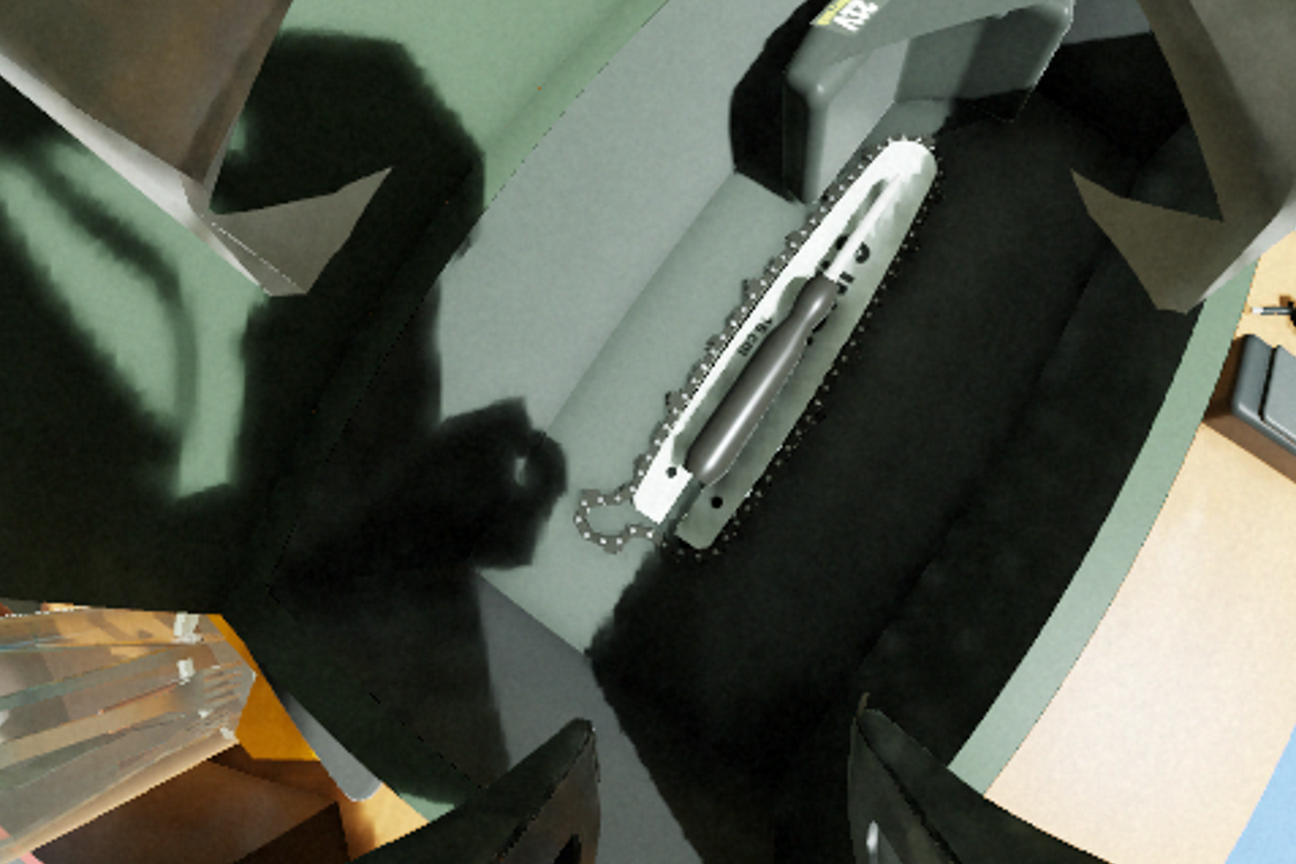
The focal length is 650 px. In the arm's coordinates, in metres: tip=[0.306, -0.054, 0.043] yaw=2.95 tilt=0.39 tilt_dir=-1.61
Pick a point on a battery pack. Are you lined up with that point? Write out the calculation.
Battery pack: pixel (916, 69)
Where the gripper would land: (753, 615)
Offset right in the image ≈ 0.067 m
Offset up in the image ≈ 0.211 m
Image right, in the arm's axes = (cos(yaw), sin(yaw)) = (cos(2.95), sin(2.95)) = (-0.982, 0.190)
Image up, in the arm's axes = (-sin(yaw), cos(yaw)) = (-0.190, -0.982)
Move = offset right × image right + offset up × image up = 0.067 × (-0.982, 0.190) + 0.211 × (-0.190, -0.982) = (-0.106, -0.194) m
Target = tip + move = (0.306, -0.054) + (-0.106, -0.194) = (0.200, -0.248) m
Length of the move = √((-0.106)² + (-0.194)²) = 0.221 m
Lined up (within 0.02 m)? 0.221 ≥ 0.02, so no
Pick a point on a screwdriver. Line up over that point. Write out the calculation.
Screwdriver: pixel (721, 438)
Where the gripper would land: (753, 615)
Offset right in the image ≈ -0.010 m
Offset up in the image ≈ 0.062 m
Image right, in the arm's axes = (cos(yaw), sin(yaw)) = (cos(2.95), sin(2.95)) = (-0.982, 0.190)
Image up, in the arm's axes = (-sin(yaw), cos(yaw)) = (-0.190, -0.982)
Move = offset right × image right + offset up × image up = -0.010 × (-0.982, 0.190) + 0.062 × (-0.190, -0.982) = (-0.002, -0.063) m
Target = tip + move = (0.306, -0.054) + (-0.002, -0.063) = (0.304, -0.117) m
Length of the move = √((-0.002)² + (-0.063)²) = 0.063 m
Lined up to begin with (within 0.02 m)? 0.063 ≥ 0.02, so no
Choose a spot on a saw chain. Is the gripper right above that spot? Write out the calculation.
Saw chain: pixel (846, 183)
Where the gripper would land: (753, 615)
Offset right in the image ≈ 0.038 m
Offset up in the image ≈ 0.167 m
Image right, in the arm's axes = (cos(yaw), sin(yaw)) = (cos(2.95), sin(2.95)) = (-0.982, 0.190)
Image up, in the arm's axes = (-sin(yaw), cos(yaw)) = (-0.190, -0.982)
Move = offset right × image right + offset up × image up = 0.038 × (-0.982, 0.190) + 0.167 × (-0.190, -0.982) = (-0.069, -0.157) m
Target = tip + move = (0.306, -0.054) + (-0.069, -0.157) = (0.237, -0.211) m
Length of the move = √((-0.069)² + (-0.157)²) = 0.171 m
Lined up (within 0.02 m)? 0.171 ≥ 0.02, so no
